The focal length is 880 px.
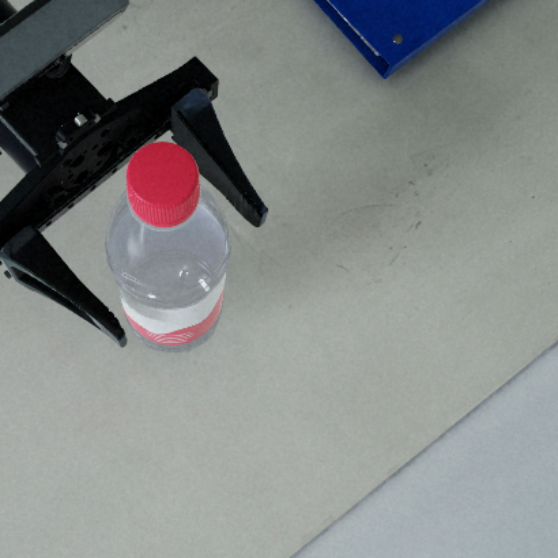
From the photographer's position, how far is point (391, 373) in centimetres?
58.0

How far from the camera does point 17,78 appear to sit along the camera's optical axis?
0.39 meters

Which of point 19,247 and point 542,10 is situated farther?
point 542,10

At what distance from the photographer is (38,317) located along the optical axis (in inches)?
22.16

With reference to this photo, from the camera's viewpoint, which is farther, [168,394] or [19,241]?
[168,394]

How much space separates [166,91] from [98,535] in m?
0.27

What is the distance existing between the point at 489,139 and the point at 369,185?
95mm

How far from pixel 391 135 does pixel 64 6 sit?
0.946 ft

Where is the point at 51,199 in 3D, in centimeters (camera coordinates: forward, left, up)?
(45.9, 11.9, 4.1)

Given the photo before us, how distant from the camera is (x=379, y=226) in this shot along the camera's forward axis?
0.61 metres

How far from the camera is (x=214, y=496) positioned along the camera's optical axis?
1.791ft

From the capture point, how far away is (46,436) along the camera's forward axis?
0.54 metres

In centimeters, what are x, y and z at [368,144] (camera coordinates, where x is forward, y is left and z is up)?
(62.1, -6.2, 9.3)

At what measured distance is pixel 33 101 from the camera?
44.5cm

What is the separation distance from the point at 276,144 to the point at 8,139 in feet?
0.68

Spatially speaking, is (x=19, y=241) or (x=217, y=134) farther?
(x=217, y=134)

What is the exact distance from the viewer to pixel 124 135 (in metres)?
0.47

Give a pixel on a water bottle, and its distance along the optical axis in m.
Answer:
[185,247], 0.395 m
